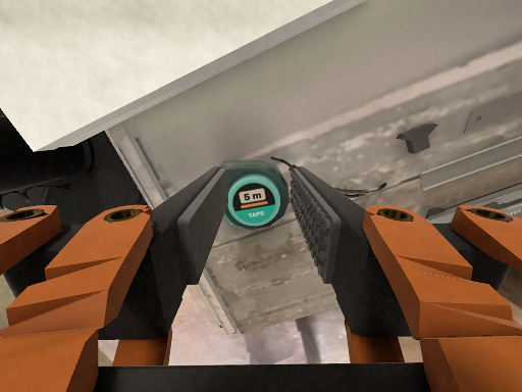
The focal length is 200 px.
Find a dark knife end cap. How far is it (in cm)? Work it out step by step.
Pixel: (418, 134)
Opposite edges: (415, 127), (424, 150)
Size in the image = √((424 − 415)² + (150 − 127)²) = 25 px
True size ≈ 2.4 cm
Depth = focal length × true size ÷ size in the image = 200 × 2.4 ÷ 25 = 19.2 cm
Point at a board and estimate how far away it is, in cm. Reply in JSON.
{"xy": [330, 13], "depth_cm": 16.2}
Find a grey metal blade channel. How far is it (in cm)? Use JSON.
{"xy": [451, 167], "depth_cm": 21.1}
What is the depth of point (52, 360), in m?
0.01
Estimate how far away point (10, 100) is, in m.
0.16
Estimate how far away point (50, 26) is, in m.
0.14
